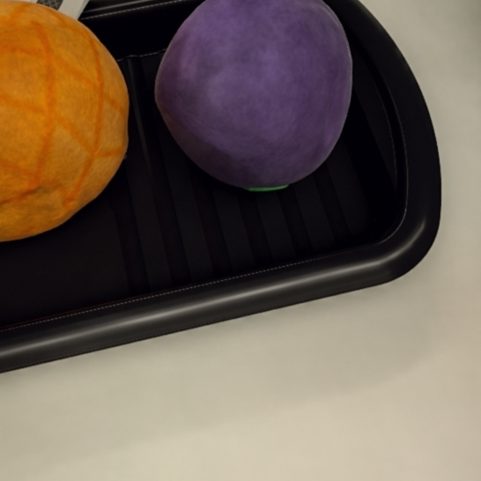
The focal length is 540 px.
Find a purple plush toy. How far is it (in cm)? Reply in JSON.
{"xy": [248, 85], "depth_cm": 16.4}
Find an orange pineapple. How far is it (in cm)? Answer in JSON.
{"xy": [17, 175], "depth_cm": 16.9}
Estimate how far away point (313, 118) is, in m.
0.181
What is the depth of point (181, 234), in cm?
22.7
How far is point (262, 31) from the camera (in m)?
0.165
